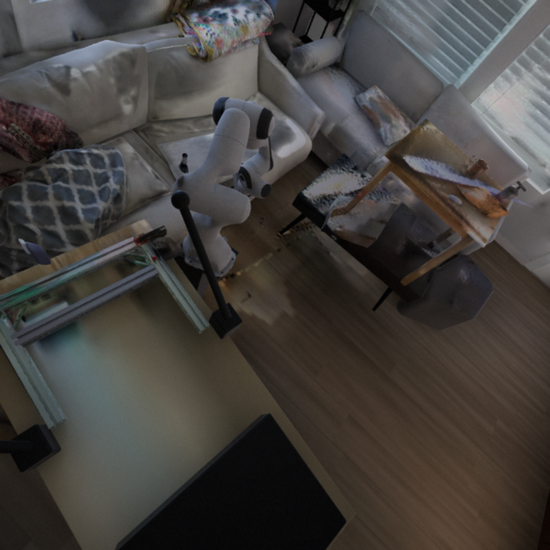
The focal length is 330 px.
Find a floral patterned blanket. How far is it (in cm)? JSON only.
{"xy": [234, 26], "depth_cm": 189.2}
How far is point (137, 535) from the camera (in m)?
0.770
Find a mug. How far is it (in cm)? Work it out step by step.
Pixel: (475, 172)
Edges: (468, 158), (481, 175)
Size in the image = √((481 - 468)² + (175 - 158)²) = 21 px
Actual size ≈ 10.9 cm
Depth = focal length · actual size / size in the image = 330 · 10.9 / 21 = 171.3 cm
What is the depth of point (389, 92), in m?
2.572
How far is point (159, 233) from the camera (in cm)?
113.3
